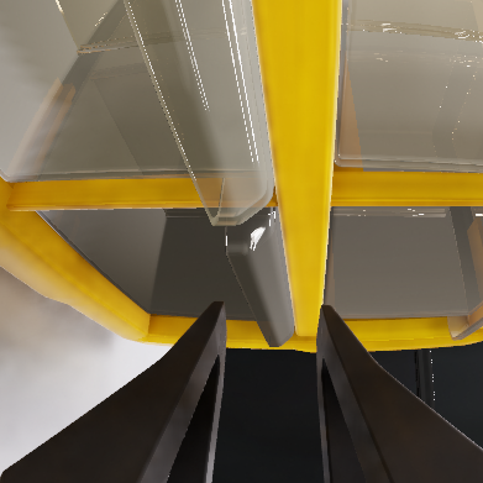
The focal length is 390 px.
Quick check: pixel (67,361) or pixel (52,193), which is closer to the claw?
Pixel (52,193)

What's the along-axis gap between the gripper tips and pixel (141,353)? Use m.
About 0.083m

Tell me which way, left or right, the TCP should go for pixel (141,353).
Left

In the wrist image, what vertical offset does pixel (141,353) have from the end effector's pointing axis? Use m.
0.122m down

